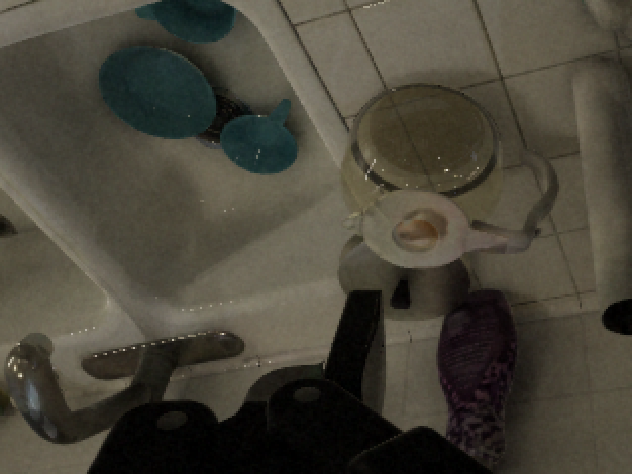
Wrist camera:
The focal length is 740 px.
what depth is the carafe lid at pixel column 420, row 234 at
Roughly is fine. Roughly 25 in
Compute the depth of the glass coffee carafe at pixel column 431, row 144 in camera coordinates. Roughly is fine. Roughly 25 in
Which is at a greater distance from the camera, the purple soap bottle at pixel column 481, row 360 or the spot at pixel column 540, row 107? The purple soap bottle at pixel column 481, row 360
